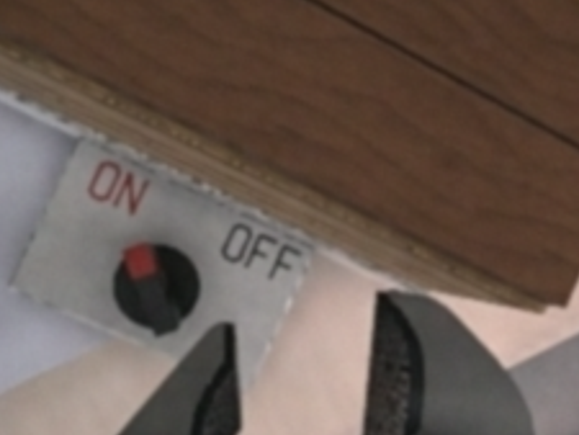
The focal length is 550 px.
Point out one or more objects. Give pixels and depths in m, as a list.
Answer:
- wooden tray [88, 91]: 0.120 m

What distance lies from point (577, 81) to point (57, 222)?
0.600 ft

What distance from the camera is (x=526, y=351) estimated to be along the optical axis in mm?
282

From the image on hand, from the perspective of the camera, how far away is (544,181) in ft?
0.393

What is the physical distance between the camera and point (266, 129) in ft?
0.373

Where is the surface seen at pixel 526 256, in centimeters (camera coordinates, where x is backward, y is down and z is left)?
(-11.8, 0.9, -5.2)

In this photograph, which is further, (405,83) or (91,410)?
(91,410)

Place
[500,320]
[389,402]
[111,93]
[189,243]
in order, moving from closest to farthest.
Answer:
[389,402]
[111,93]
[189,243]
[500,320]

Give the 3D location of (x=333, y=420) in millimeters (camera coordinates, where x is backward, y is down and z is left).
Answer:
(-268, 103, -22)

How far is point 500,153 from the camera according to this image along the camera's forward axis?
4.69 inches

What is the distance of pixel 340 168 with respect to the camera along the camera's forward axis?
4.53 inches

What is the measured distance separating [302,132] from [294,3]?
2.5 cm

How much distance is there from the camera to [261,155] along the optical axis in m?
0.113

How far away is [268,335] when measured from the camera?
0.737 ft

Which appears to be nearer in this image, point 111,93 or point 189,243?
point 111,93

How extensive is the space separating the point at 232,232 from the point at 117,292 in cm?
5.1

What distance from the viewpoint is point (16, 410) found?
252 mm

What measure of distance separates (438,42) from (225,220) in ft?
0.416
